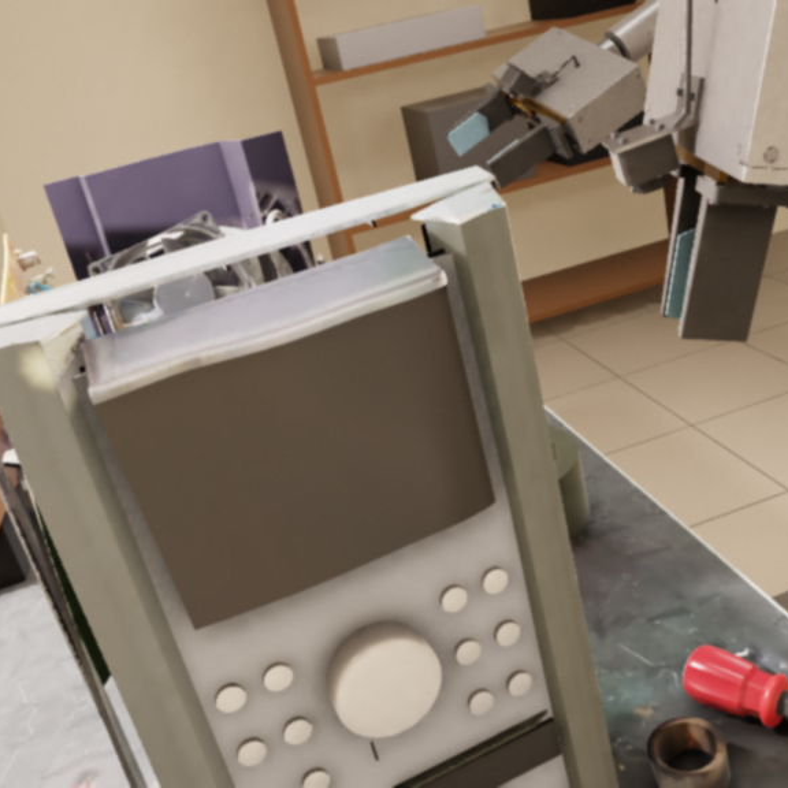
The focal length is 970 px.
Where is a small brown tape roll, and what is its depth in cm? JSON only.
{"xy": [692, 738], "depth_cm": 48.2}
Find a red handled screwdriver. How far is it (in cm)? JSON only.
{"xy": [744, 686], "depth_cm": 48.6}
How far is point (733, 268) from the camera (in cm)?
41.7
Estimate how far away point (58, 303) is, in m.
0.31
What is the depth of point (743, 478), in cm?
212.6
